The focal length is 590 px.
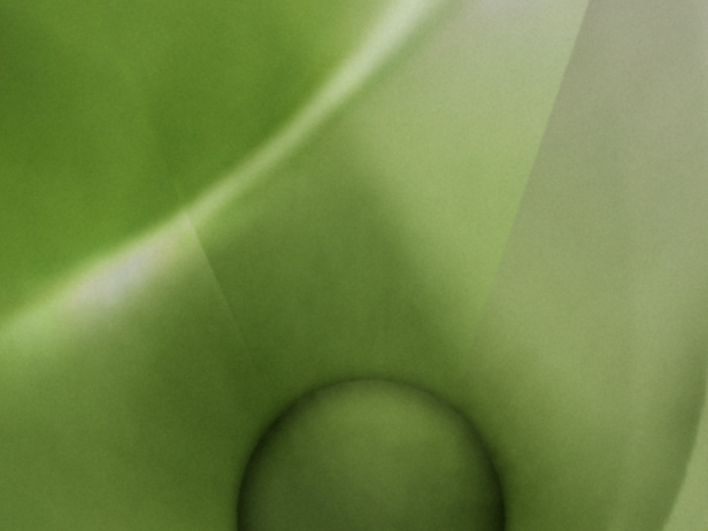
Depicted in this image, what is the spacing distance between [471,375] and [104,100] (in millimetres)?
82

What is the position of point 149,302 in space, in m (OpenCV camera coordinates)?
(-0.027, 0.005, 0.079)

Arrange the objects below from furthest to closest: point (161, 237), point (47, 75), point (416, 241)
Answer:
point (416, 241), point (161, 237), point (47, 75)

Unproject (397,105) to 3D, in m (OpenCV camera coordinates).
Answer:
(0.006, -0.021, 0.079)

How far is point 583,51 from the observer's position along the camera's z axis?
63 mm

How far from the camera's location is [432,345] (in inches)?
4.62

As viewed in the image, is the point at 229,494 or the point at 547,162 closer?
the point at 547,162

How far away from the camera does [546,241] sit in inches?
3.20

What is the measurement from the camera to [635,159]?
0.208ft

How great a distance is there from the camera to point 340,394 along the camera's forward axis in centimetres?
13.2

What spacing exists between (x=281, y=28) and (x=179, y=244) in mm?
31

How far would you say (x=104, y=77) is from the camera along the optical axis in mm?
61

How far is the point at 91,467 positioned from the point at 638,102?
68mm

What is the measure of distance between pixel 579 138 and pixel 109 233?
5.6cm

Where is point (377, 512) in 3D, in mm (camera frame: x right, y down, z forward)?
(5, 49, 116)

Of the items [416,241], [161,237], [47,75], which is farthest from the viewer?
[416,241]

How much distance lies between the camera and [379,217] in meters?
0.094

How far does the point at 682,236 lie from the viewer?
6.0 cm

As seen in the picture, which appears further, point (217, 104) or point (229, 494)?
point (229, 494)

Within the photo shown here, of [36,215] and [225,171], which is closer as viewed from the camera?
[36,215]

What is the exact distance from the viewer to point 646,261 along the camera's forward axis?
0.066 meters

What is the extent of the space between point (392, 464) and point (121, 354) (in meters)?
0.068

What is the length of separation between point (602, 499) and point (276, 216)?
0.059 m
